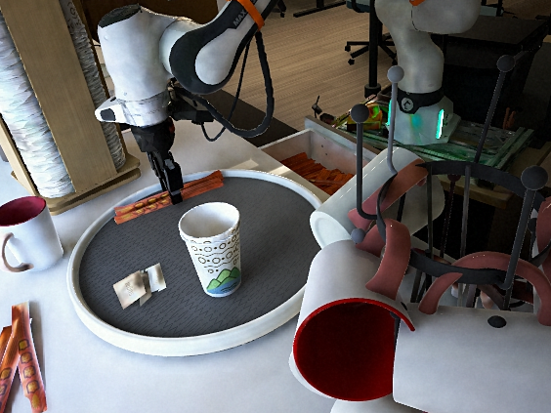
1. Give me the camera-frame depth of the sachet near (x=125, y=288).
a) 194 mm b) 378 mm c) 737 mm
c
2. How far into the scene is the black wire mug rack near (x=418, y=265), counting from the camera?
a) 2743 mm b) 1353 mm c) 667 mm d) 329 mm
d
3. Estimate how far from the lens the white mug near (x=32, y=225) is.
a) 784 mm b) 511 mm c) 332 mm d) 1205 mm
a
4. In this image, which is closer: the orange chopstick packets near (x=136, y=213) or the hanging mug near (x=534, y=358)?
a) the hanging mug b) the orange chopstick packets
a
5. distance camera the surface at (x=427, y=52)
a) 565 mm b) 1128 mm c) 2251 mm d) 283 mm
b
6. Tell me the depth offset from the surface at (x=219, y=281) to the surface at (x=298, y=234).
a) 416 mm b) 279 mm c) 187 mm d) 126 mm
d
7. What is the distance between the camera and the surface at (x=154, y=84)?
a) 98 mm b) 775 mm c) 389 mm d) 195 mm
b
